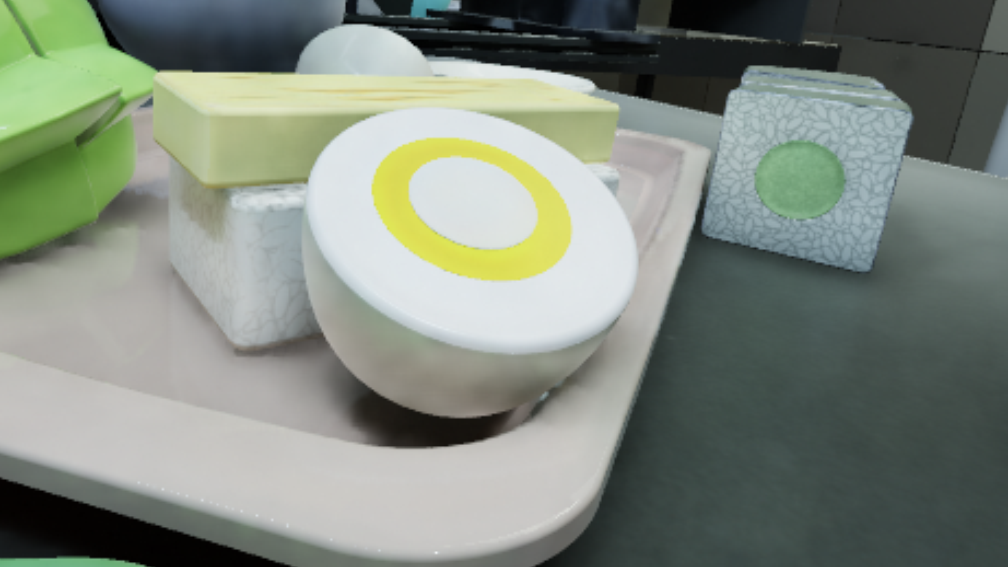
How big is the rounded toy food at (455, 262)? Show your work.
Physical size: about 3.7 cm
Endpoints: (303, 262), (638, 262)
Size in pixels = 638 - 303 = 335 px
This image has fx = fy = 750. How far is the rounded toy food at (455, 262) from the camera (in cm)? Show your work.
Depth = focal length * physical size / size in pixels = 750 * 3.7 / 335 = 8.3 cm
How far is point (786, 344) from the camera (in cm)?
12.9
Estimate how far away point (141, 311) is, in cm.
11.3
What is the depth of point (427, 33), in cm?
57.9
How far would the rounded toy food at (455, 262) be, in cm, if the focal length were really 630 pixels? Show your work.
Depth = focal length * physical size / size in pixels = 630 * 3.7 / 335 = 7.0 cm
